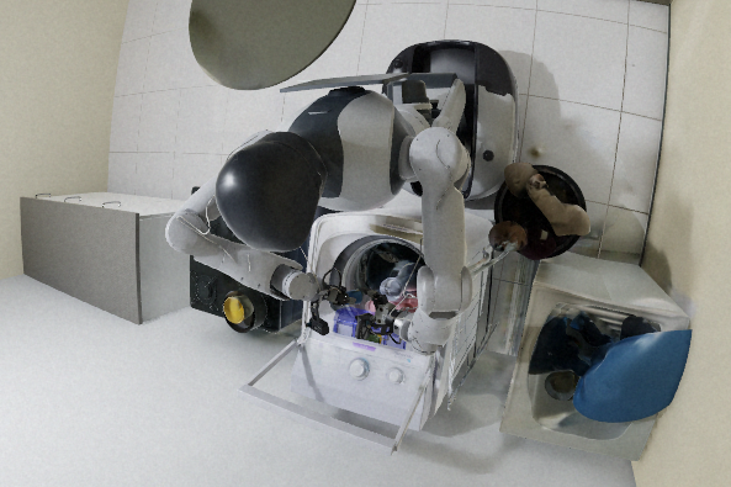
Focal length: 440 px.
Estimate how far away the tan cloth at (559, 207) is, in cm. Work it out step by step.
Real span ≈ 28.5 cm
Opposite edges: (536, 173), (579, 235)
Apparent span = √((579 − 536)² + (235 − 173)²) = 75 px
Distance = focal length × real span ÷ apparent span = 440 × 28.5 ÷ 75 = 167.2 cm
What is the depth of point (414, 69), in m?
1.782
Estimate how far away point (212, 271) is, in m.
1.843
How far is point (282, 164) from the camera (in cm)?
71.1
